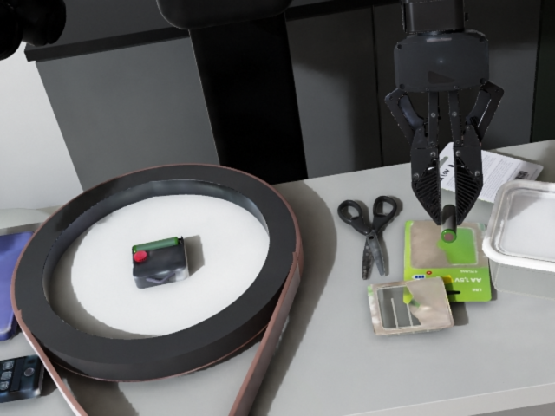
Find the depth of the round disc at (125, 302). [m] -> 0.83 m
need distance the clear plastic box at (519, 284) to the black handled scissors at (357, 224)
[m] -> 0.19 m
Would you say the battery at (451, 221) is behind pixel (94, 61), depth-wise, from the camera's view? Yes or no? -> no
Let me know the depth of the clear plastic box at (519, 284). [m] -> 0.77 m
